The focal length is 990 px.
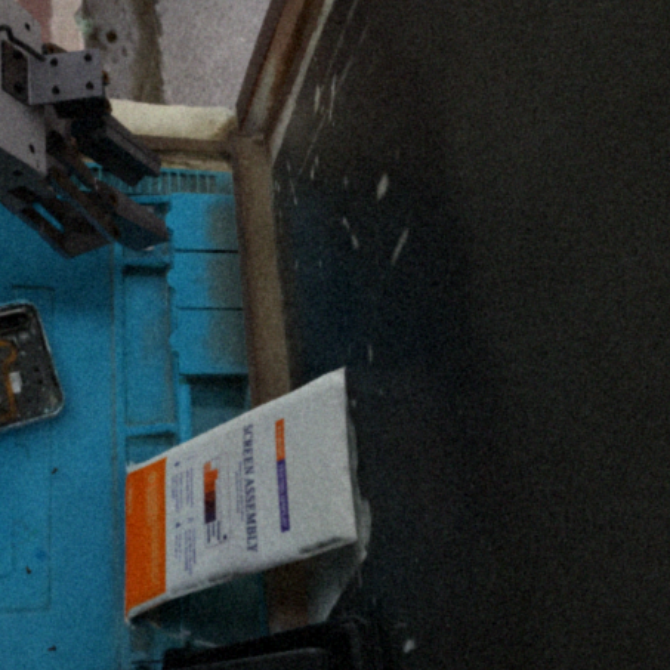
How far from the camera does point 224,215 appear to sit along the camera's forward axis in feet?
2.05

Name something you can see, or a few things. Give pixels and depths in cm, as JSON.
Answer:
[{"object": "phone board cover", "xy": [31, 377], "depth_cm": 55.0}, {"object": "white packet", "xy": [219, 506], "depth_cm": 47.9}]

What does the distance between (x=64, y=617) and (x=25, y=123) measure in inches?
10.05

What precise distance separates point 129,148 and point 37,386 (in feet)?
0.47

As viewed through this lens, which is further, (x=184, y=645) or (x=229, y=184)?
(x=229, y=184)

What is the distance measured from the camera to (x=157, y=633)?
1.728 ft

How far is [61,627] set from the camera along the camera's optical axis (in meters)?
0.51

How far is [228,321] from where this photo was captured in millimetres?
596

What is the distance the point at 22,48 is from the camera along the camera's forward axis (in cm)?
44.5

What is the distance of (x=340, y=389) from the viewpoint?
0.45m

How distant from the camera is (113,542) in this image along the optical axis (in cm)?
53.8

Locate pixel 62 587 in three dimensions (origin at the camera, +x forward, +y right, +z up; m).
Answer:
(0.520, -0.144, -0.133)

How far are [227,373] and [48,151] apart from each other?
17.3cm

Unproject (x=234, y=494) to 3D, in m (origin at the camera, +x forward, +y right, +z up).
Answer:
(0.474, -0.048, -0.076)

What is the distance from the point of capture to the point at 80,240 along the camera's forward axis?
501mm

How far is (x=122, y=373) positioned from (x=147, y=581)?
0.414 ft
